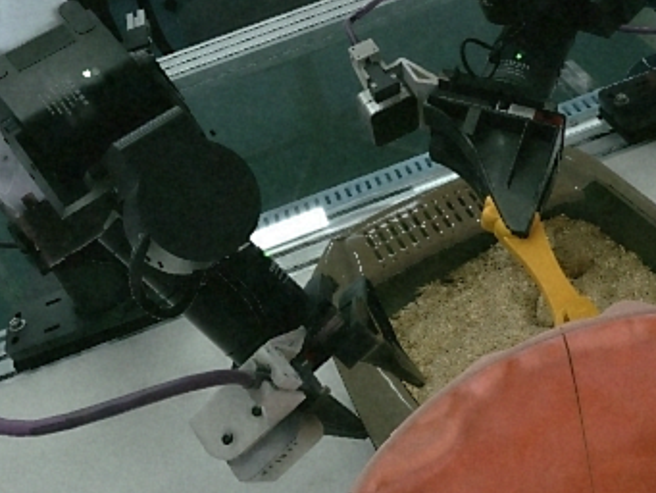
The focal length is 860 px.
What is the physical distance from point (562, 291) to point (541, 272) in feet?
0.066

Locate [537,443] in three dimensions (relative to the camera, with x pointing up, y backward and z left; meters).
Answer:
(-0.080, -0.339, -0.085)

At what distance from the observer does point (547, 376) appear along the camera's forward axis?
32.3cm

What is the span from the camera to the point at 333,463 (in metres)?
0.621

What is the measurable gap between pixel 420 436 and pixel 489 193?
32.1 centimetres

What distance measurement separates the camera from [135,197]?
1.294 feet

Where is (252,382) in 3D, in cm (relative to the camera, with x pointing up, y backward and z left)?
(-5.8, -37.0, 3.2)

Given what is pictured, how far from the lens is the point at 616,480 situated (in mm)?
364

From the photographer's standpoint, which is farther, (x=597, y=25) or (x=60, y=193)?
(x=597, y=25)

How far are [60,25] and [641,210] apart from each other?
391 mm

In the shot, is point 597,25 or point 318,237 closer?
point 597,25

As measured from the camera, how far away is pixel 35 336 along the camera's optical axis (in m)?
0.812

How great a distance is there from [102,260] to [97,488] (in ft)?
0.640

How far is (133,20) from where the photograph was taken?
4.832 feet

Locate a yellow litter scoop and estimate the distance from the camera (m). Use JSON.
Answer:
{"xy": [570, 301], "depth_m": 0.529}

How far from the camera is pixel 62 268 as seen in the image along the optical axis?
2.544 ft

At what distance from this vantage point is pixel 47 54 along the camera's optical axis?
45.9 centimetres
